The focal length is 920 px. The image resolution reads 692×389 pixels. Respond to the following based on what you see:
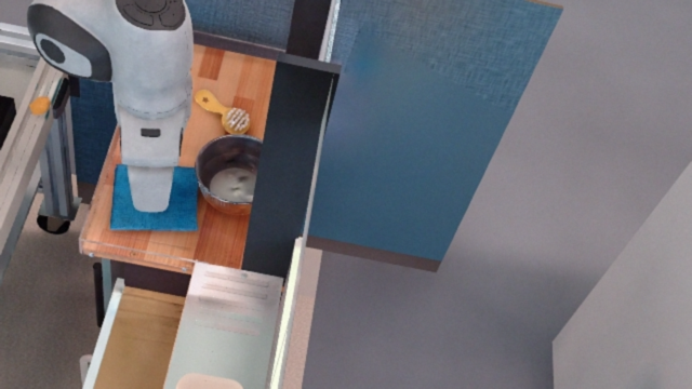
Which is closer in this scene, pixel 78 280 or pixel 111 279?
pixel 111 279

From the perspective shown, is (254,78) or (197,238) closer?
(197,238)

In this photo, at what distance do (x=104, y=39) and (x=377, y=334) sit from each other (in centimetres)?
95.0

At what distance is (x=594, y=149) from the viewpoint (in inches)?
83.91

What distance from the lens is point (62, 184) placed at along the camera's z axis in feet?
5.226

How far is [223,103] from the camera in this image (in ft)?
4.352

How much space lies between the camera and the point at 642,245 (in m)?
1.418

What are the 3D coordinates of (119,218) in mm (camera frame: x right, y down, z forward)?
(-288, 31, 1171)

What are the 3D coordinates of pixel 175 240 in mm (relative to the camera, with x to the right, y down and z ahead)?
(-217, 59, 1175)

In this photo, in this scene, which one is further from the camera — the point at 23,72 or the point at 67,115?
the point at 67,115

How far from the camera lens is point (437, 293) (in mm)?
1817

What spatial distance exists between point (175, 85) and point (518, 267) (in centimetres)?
108.1

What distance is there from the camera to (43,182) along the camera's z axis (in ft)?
5.228

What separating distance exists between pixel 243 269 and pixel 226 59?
38.1 centimetres

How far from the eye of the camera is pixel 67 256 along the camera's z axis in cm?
171.7

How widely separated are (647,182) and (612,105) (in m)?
0.233

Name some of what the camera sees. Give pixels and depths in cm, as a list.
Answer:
- yellow scrubber [231,116]: 129.1 cm

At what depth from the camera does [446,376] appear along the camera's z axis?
5.614ft
